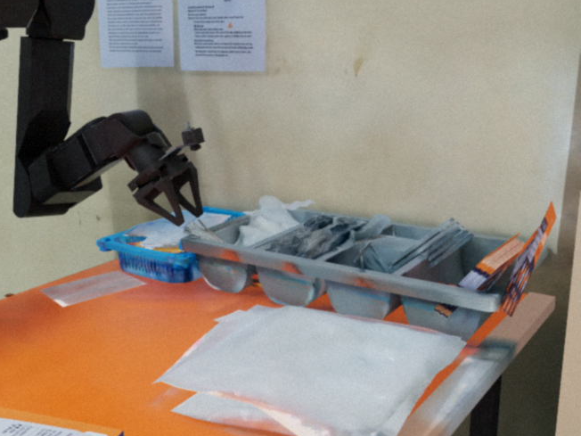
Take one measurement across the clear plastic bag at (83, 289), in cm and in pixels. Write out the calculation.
Physical size ≈ 15.0 cm
Opposite edges: (50, 298), (134, 277)
Apparent size = √((134 - 50)² + (298 - 277)²) = 87 px
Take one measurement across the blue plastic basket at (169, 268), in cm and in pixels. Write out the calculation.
Physical size ≈ 19.7 cm
Opposite edges: (97, 239), (200, 277)
Apparent size = √((200 - 97)² + (277 - 239)²) = 110 px
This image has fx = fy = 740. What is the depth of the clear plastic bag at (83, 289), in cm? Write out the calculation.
Distance = focal length · physical size / apparent size = 740 · 15.0 / 87 = 127.6 cm
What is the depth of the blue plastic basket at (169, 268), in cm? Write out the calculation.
Distance = focal length · physical size / apparent size = 740 · 19.7 / 110 = 132.5 cm
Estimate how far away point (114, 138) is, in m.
1.19
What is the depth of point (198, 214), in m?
1.22
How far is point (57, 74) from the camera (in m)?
1.35
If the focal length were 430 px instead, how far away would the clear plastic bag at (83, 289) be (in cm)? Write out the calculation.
Distance = focal length · physical size / apparent size = 430 · 15.0 / 87 = 74.1 cm
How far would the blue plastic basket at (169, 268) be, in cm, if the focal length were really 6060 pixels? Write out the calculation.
Distance = focal length · physical size / apparent size = 6060 · 19.7 / 110 = 1085.3 cm
